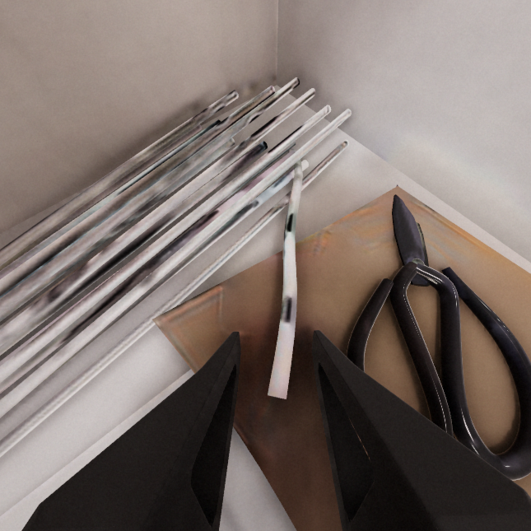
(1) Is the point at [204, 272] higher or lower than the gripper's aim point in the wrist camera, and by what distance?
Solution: up 1.5 cm
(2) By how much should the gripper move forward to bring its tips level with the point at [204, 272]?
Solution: around 4.6 cm
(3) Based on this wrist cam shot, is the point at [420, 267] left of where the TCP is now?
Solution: no
